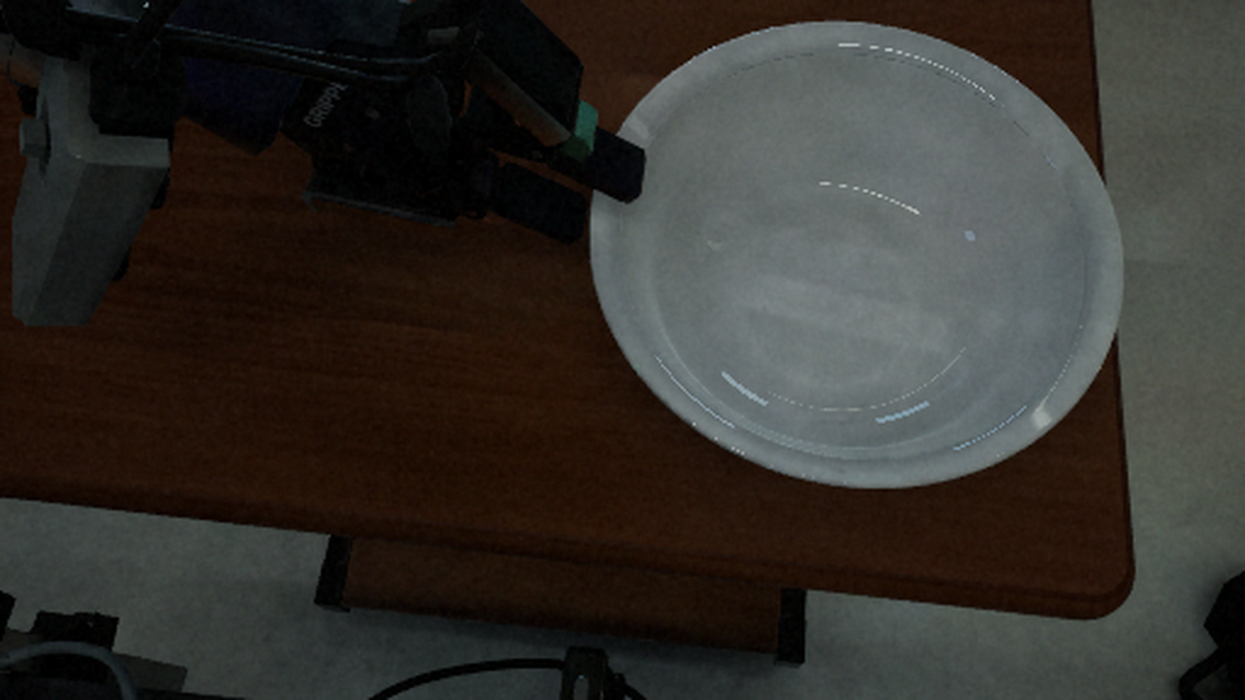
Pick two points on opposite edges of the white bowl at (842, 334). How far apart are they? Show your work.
Real size ~ 20.8 cm
Edges: (588, 255), (1122, 255)
Size in pixels = 1122 - 588 = 534 px
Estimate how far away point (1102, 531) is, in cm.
43.4
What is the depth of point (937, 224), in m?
0.476
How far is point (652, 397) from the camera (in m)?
0.460
